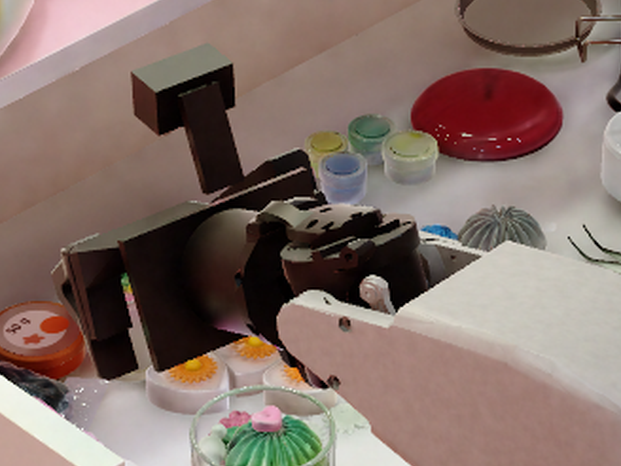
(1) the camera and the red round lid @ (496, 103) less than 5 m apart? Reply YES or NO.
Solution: YES
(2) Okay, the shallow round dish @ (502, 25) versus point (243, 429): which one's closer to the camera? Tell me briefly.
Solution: It's point (243, 429).
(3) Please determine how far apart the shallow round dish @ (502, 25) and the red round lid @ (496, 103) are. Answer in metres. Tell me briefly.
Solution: Best guess: 0.11 m.
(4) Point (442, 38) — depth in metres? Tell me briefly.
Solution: The depth is 2.53 m.
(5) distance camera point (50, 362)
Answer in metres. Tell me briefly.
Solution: I'd estimate 2.22 m.
